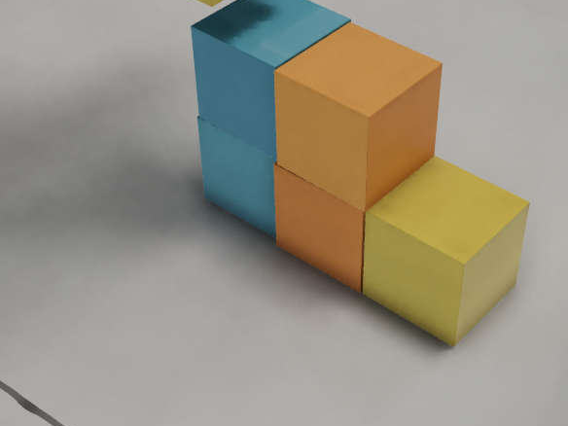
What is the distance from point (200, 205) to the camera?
42.7cm

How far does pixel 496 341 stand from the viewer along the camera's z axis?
1.214 ft

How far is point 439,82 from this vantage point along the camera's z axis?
361 millimetres

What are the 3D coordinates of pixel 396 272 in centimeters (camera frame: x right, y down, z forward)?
(3.9, 2.1, 36.8)

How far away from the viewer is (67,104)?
480 millimetres

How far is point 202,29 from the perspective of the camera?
0.375 metres

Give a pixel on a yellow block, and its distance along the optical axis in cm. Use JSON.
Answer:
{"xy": [451, 231], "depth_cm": 35.3}

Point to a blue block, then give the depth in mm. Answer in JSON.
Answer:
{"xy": [252, 195], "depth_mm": 407}

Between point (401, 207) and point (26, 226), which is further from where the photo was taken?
point (26, 226)

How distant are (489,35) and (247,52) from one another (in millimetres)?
192

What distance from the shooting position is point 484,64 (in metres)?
0.498

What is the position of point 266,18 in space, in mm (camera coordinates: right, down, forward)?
(-6, -68, 379)

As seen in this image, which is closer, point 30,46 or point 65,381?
point 65,381

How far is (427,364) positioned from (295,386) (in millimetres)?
46

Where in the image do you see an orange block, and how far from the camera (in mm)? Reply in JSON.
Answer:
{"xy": [320, 230], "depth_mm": 385}

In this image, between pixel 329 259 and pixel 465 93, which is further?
pixel 465 93

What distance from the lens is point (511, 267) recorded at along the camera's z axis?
37.8 centimetres

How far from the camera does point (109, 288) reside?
0.394 metres

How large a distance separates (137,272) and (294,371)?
0.075 m

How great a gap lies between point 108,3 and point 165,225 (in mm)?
173
